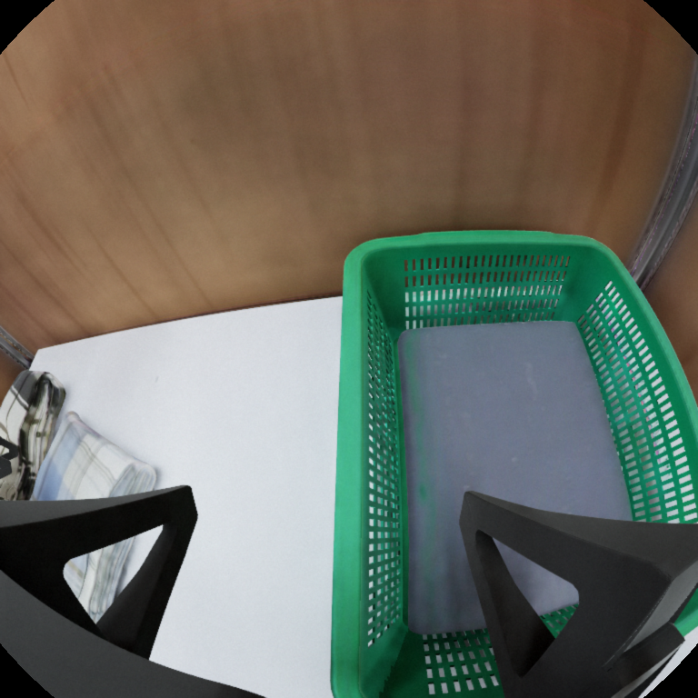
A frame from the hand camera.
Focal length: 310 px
The estimated distance from the green plastic basket near <384, 273> to the point at <223, 673> is 40.4 cm.
Checking the point at <361, 314> against the point at <521, 336>, the one with less depth is the point at <361, 314>.
The camera is separated from the point at <151, 204> by 25.6 cm.
The green plastic basket near <384, 273> sits 27.1 cm from the camera.
The actual distance between the point at <521, 336> and the point at <151, 204> is close to 38.5 cm.
The distance between the lens and the point at <503, 574> is 6.6 cm.
The point at <110, 475> appears at a camera distance of 24.5 cm.
